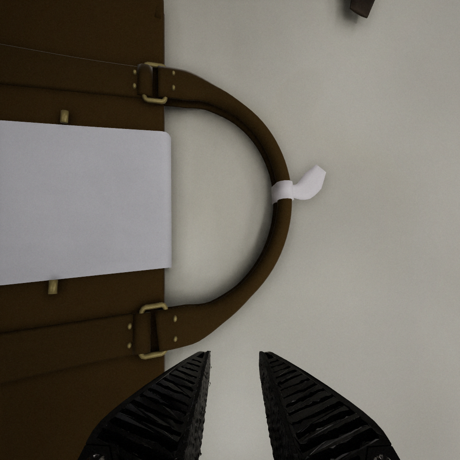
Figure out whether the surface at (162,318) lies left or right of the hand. Left.
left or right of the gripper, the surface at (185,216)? Left.
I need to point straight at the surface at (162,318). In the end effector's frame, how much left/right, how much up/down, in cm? 5.1 centimeters to the left, 1.8 centimeters down.
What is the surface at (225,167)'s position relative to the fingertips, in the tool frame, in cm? 0.7 centimeters to the left, 9.3 centimeters up, 14.0 centimeters forward.
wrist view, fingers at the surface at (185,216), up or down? Up.
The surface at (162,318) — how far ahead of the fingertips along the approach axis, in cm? 6.4 centimeters.
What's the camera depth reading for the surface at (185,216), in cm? 21.9 centimeters.
